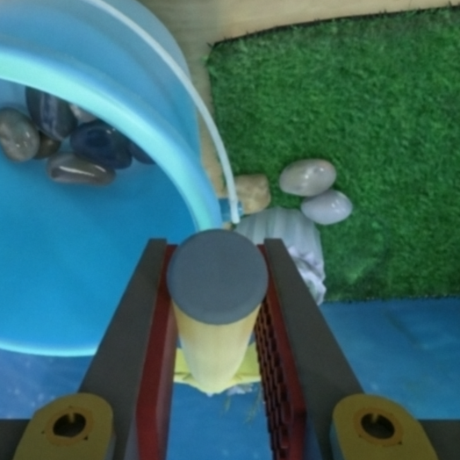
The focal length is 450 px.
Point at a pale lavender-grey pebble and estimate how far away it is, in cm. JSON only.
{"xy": [322, 210], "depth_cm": 41.4}
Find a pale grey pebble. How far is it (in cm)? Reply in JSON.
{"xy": [319, 170], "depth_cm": 38.5}
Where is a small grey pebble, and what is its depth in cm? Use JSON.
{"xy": [17, 125], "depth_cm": 35.6}
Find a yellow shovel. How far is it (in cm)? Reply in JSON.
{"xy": [198, 284], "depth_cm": 8.7}
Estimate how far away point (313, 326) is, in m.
0.08
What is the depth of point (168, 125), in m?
0.19
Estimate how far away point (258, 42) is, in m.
0.33
